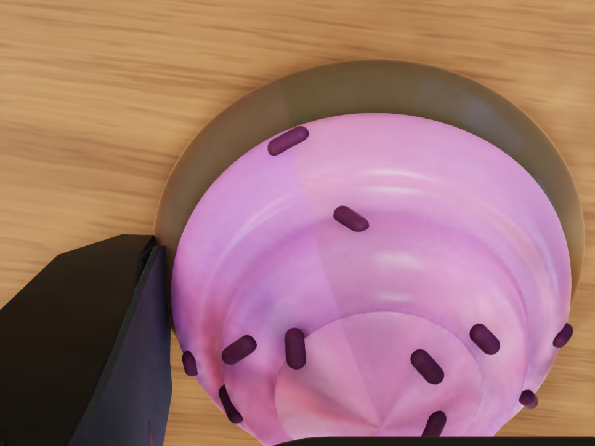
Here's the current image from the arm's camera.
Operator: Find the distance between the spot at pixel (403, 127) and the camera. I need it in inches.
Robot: About 3.1 inches
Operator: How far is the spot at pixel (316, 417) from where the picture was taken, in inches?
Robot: About 3.0 inches
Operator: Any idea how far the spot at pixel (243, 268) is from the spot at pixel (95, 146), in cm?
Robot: About 4.6 centimeters
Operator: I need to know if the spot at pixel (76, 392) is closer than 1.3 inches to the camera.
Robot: No
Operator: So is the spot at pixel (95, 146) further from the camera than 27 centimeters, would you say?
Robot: No
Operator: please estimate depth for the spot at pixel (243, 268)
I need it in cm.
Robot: About 8.0 centimeters
